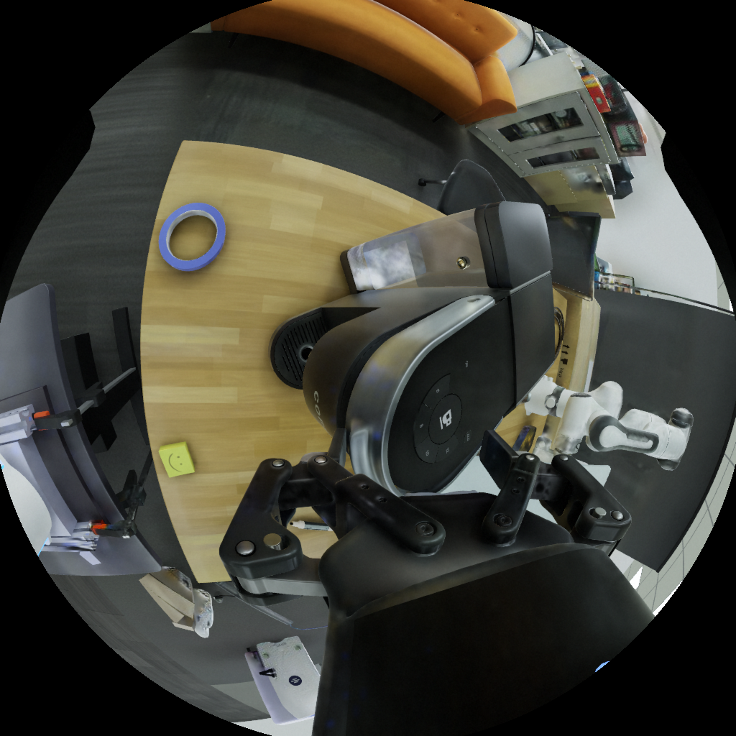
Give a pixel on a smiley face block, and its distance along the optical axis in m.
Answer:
(171, 456), 0.322 m

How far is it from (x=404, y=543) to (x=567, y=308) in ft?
4.85

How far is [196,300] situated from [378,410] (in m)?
0.34

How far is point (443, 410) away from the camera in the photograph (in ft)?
0.54

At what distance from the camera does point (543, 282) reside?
0.736 ft

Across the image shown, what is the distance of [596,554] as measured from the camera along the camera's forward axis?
2.7 cm

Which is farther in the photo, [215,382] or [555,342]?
[555,342]

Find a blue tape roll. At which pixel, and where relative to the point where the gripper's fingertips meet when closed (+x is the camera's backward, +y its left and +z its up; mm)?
(204, 259), offset (-129, 259, 196)

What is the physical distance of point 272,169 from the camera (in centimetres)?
32.4

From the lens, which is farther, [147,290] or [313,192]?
[313,192]

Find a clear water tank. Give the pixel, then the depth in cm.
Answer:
(445,238), 22.5 cm

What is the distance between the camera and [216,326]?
1.133ft

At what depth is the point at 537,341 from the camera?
0.23 metres

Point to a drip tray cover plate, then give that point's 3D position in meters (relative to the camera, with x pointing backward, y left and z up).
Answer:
[279,351], at (-0.374, 0.131, 0.025)

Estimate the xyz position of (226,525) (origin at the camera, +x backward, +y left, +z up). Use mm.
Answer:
(-405, 284, -316)

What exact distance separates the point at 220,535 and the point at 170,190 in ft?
2.06

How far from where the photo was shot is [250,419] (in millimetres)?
401

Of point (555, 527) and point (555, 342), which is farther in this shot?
point (555, 342)

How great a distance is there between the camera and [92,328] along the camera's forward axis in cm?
62.8

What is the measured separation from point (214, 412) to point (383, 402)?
1.153ft

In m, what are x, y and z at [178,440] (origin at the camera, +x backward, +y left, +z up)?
(-0.340, 0.310, -0.118)
